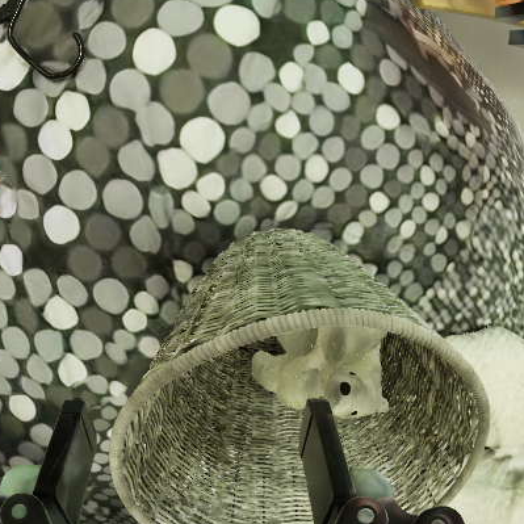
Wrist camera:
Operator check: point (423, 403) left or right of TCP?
Right.
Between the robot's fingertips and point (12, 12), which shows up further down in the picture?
The robot's fingertips.
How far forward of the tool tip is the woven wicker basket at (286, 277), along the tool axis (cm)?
Roughly 12.9 cm.
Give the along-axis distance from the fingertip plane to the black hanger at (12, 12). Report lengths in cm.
Roughly 32.5 cm.
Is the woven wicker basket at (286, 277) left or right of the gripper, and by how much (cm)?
5.2 cm to the right.
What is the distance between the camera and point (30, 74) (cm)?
Roughly 34.6 cm.
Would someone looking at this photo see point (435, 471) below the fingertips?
Yes.
